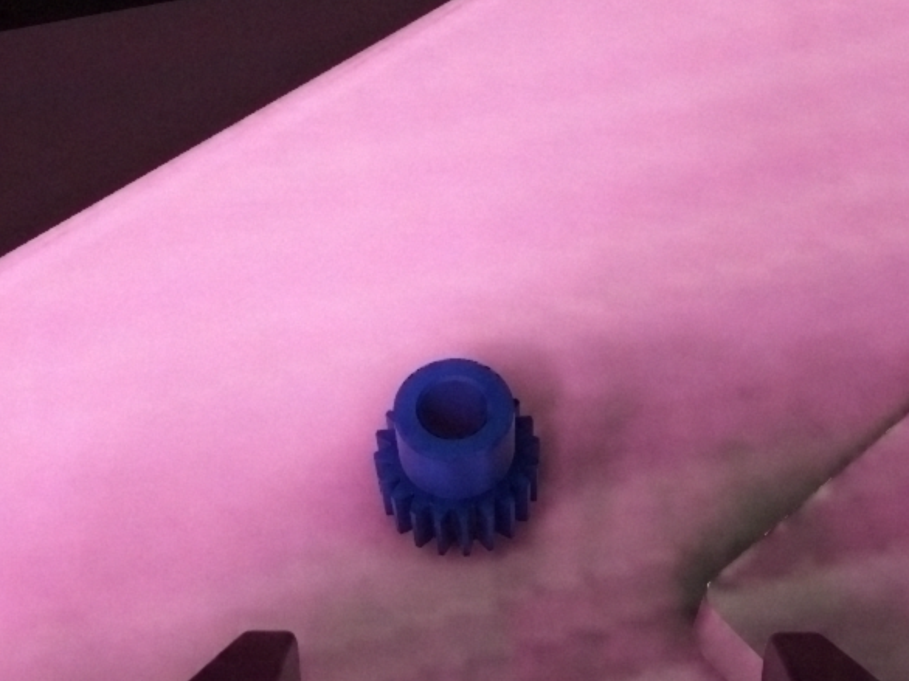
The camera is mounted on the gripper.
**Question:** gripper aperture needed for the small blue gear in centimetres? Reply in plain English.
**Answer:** Roughly 2 centimetres.

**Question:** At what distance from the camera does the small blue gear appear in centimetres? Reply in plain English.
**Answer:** Its depth is about 15 centimetres.

